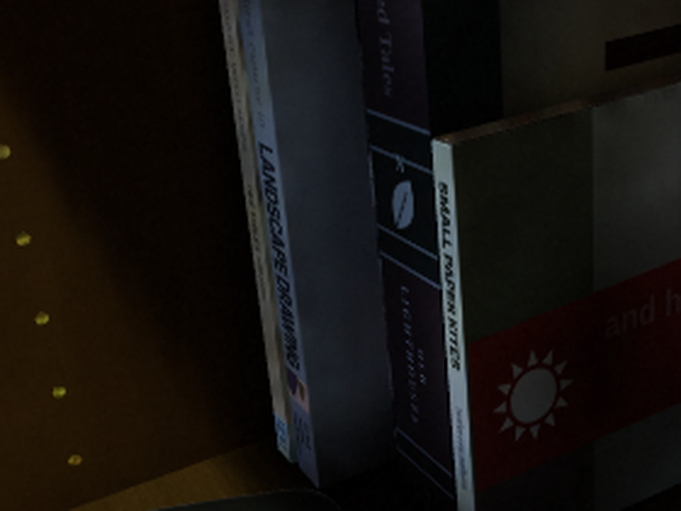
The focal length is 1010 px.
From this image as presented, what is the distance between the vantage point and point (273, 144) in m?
0.34

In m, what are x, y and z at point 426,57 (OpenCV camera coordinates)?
(0.024, -0.056, 0.289)

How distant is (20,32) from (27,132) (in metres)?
0.03

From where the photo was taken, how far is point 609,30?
317 millimetres

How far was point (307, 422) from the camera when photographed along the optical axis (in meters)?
0.38

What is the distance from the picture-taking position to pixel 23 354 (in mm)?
358

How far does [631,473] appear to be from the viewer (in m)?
0.37

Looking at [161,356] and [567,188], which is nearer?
[567,188]

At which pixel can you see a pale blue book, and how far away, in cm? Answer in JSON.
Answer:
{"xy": [324, 156], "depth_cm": 34.5}

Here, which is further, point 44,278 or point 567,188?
point 44,278

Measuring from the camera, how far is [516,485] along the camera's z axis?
0.34 metres

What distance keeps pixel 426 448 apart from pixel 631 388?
0.07m

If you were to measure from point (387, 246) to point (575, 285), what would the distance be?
6.2cm

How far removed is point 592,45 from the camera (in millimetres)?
316

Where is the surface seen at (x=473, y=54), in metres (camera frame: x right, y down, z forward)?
(0.038, -0.058, 0.296)

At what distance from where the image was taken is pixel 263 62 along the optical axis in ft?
1.06

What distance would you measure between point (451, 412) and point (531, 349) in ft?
0.11

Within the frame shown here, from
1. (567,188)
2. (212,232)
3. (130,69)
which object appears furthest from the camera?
(212,232)
